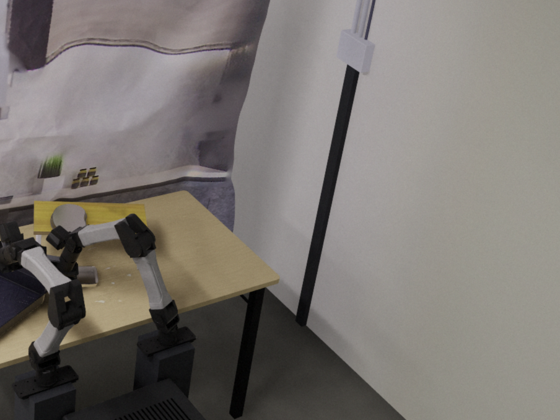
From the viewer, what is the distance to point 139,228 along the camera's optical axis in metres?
3.36

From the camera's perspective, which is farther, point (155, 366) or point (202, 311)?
point (202, 311)

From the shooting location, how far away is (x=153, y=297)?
340.4 centimetres

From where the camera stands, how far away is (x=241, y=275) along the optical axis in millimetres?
3889

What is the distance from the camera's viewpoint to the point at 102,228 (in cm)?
338.4

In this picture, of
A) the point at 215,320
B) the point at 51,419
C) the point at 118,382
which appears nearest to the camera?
the point at 51,419

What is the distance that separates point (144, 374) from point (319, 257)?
4.461 ft

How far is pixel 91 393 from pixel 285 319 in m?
1.05

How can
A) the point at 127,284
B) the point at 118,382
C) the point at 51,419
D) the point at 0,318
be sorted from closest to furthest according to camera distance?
the point at 51,419 → the point at 0,318 → the point at 127,284 → the point at 118,382

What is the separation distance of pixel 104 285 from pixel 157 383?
0.46 m

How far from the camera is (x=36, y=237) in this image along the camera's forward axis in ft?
12.77

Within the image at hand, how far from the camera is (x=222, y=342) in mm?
4697

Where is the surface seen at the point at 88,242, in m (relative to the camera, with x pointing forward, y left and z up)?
(3.434, 0.639, -0.109)

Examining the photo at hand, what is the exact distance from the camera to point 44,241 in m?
3.88

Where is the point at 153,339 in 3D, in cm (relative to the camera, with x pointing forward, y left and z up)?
(348.8, 43.0, -44.1)

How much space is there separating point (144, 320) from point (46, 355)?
1.622ft

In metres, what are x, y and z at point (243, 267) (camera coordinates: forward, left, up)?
(3.935, 0.141, -0.223)

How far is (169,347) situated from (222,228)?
79.7 cm

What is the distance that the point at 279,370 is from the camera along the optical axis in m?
4.59

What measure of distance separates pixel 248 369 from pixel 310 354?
618mm

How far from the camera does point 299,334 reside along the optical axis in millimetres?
4831

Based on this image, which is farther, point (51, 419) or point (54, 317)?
point (51, 419)
